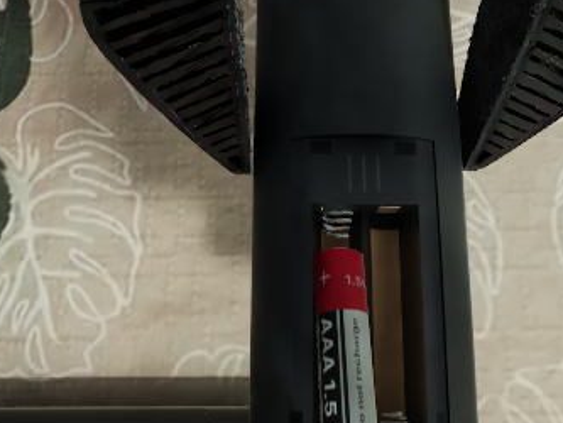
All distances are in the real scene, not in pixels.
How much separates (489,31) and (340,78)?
0.032 metres

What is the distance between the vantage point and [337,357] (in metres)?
0.117

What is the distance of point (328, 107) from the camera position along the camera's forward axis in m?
0.131

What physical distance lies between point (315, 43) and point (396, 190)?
1.50 inches

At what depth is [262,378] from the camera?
126 millimetres

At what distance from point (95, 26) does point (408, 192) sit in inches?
2.74

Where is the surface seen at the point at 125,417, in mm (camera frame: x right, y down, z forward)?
(-48, 64, 195)

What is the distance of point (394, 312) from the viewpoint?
134 mm

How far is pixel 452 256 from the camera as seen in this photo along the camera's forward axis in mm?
129

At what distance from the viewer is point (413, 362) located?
0.423ft

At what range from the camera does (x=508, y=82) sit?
0.120 metres

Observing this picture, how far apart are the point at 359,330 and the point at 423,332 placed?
14 mm

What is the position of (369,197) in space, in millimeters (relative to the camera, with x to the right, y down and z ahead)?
(18, -3, 129)

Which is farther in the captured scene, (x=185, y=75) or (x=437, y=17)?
(x=437, y=17)

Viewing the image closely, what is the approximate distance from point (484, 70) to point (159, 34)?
6.9cm

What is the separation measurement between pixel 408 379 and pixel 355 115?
0.056 meters

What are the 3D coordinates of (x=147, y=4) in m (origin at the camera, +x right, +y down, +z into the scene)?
(-0.023, -0.036, 0.105)

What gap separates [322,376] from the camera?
0.386 ft

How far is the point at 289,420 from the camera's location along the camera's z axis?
0.122m
